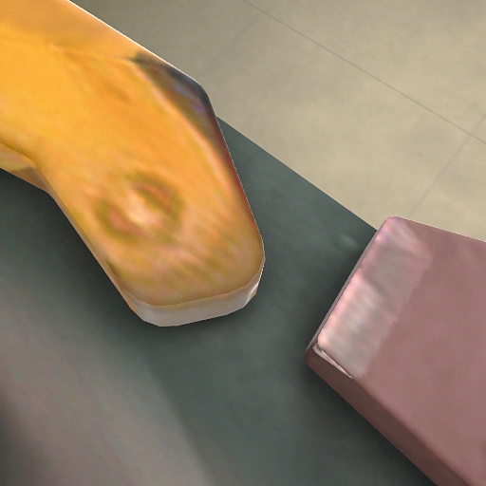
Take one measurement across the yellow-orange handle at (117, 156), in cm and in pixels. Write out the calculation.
Physical size ≈ 6.4 cm
Edges: (61, 209), (198, 83)
Apparent size = sqrt((198 - 61)^2 + (209 - 83)^2) = 186 px
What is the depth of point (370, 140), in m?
1.207
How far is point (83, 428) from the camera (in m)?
0.166
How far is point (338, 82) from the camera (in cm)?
127.0
